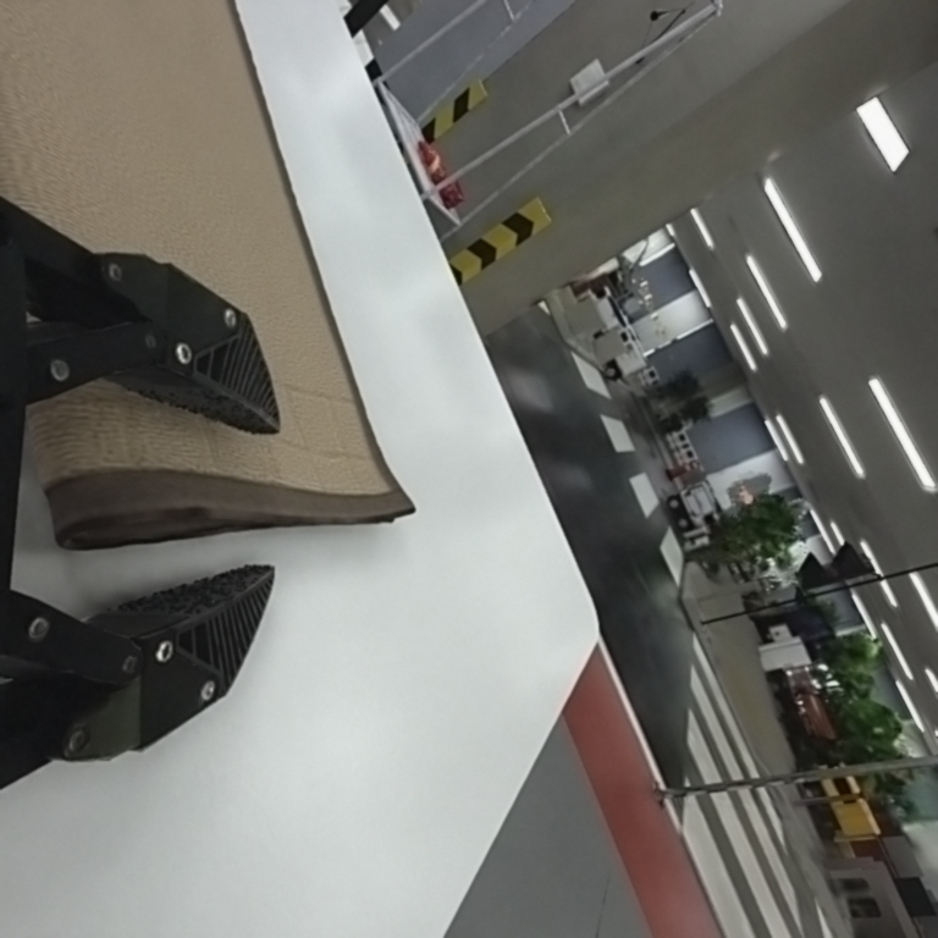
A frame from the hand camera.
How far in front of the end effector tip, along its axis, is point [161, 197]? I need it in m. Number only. 0.011
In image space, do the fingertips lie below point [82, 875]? no
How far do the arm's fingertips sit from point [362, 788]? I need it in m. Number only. 0.123
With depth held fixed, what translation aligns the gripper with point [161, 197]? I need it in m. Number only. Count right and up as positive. (-0.060, 0.135)
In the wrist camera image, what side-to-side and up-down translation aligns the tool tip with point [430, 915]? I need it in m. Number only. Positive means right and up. (0.062, -0.171)
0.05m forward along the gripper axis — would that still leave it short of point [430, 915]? no
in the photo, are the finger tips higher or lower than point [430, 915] higher
